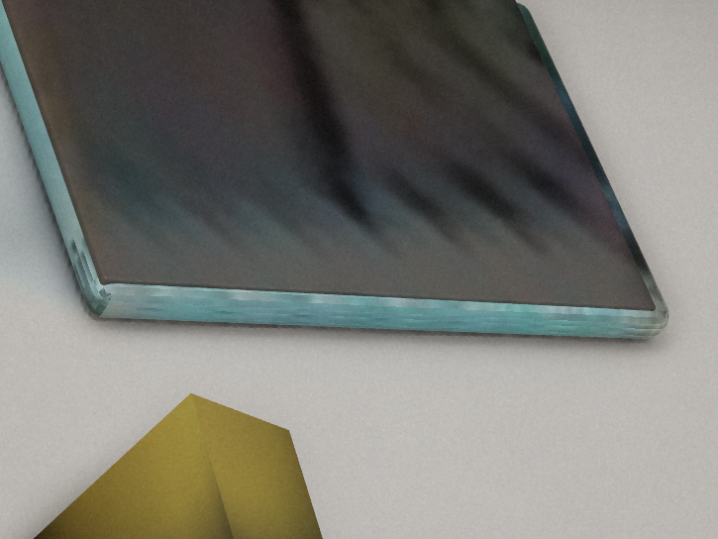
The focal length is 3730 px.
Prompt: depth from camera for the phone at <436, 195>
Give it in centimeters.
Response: 62.9 centimeters.

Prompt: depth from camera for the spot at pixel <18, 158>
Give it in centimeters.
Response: 60.6 centimeters.

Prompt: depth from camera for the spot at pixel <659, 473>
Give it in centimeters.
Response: 62.6 centimeters.

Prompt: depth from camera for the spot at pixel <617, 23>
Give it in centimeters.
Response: 69.1 centimeters.

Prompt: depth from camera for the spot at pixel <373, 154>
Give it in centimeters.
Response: 62.8 centimeters.

